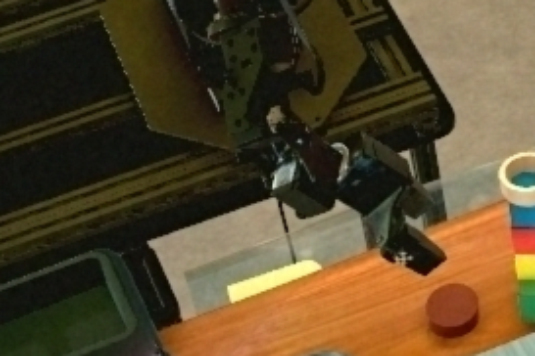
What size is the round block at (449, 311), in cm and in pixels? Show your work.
Real size: about 4.2 cm
Endpoints: (425, 311), (480, 311)
Size in pixels = 480 - 425 = 55 px
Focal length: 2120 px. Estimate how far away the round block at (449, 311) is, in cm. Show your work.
Distance = focal length * real size / size in pixels = 2120 * 4.2 / 55 = 161.9 cm
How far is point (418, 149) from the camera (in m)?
1.884
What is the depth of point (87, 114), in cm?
187.4
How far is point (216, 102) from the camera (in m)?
1.807
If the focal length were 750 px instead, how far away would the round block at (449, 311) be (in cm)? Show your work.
Distance = focal length * real size / size in pixels = 750 * 4.2 / 55 = 57.3 cm
